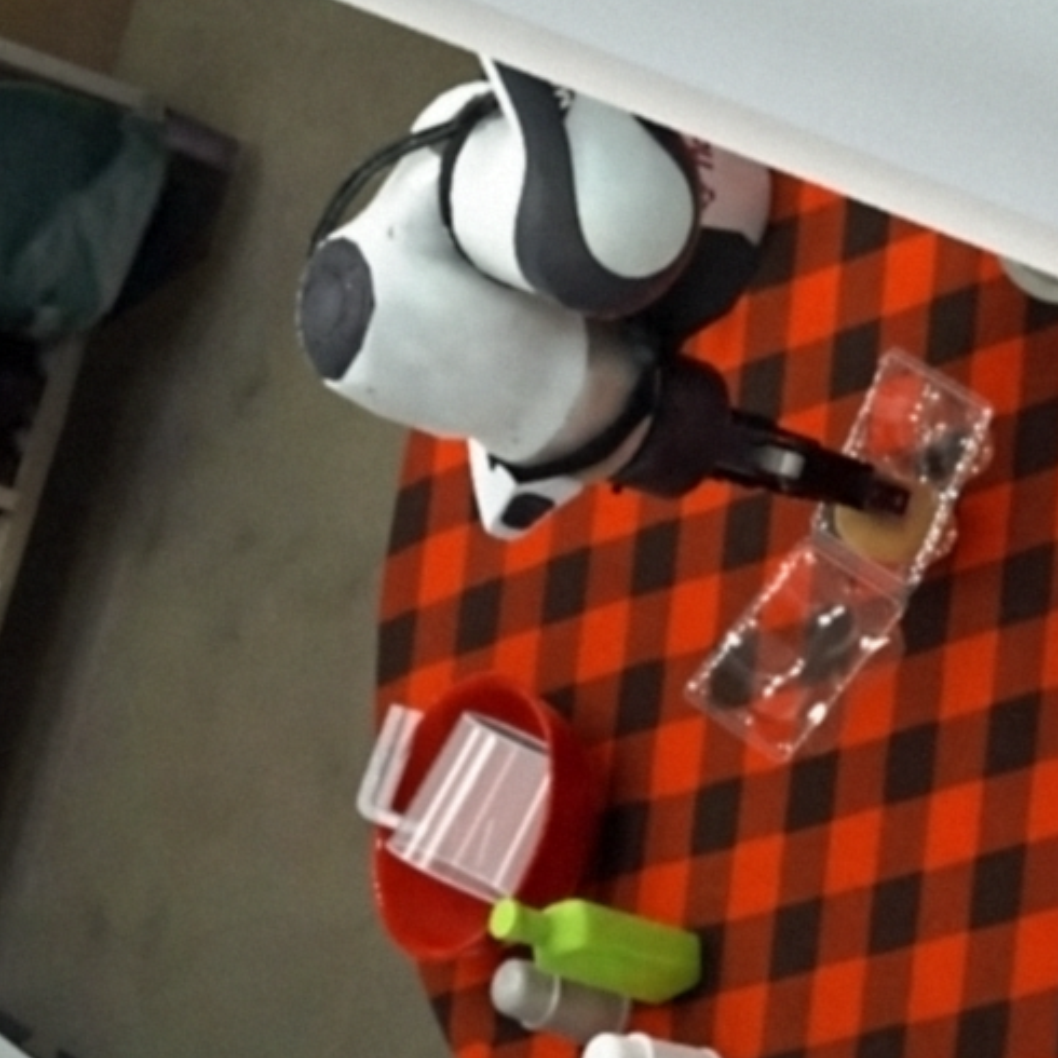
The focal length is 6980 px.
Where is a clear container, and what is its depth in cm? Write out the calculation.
Position in the image: (489, 834)
Edges: (427, 872), (485, 717)
Span in the image = sqrt((485 - 427)**2 + (872 - 717)**2) = 165 px
Physical span ~ 9.4 cm
Distance = focal length * physical span / span in the image = 6980 * 9.4 / 165 = 397.6 cm
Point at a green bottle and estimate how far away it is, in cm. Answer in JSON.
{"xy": [562, 942], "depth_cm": 367.3}
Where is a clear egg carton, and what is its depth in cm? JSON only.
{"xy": [795, 687], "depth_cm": 370.1}
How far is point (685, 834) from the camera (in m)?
3.77
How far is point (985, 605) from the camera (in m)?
3.62
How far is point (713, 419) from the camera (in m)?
3.54
